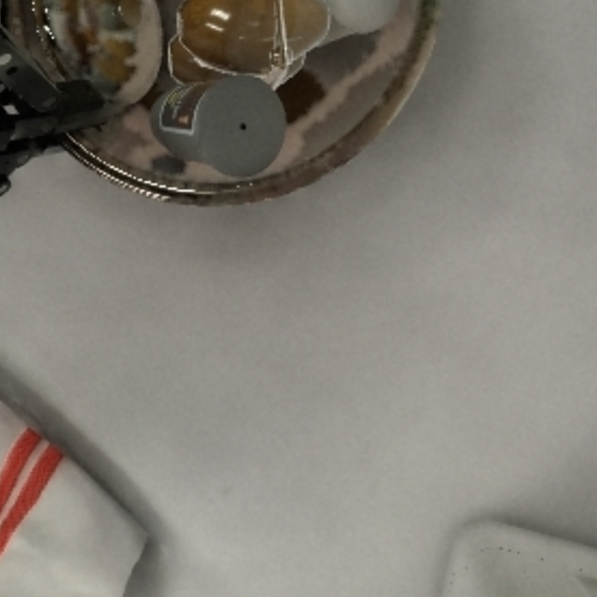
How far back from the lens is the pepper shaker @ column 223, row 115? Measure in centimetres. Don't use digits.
Forty centimetres
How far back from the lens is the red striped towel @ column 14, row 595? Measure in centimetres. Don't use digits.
Forty-six centimetres
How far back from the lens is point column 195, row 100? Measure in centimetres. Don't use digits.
Forty-one centimetres
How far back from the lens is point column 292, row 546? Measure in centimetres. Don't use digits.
Fifty centimetres
